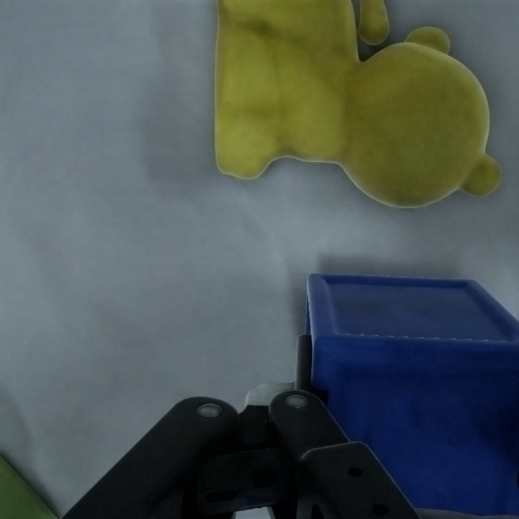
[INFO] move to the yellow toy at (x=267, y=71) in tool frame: Left by 39 mm, up by 84 mm and forward by 13 mm
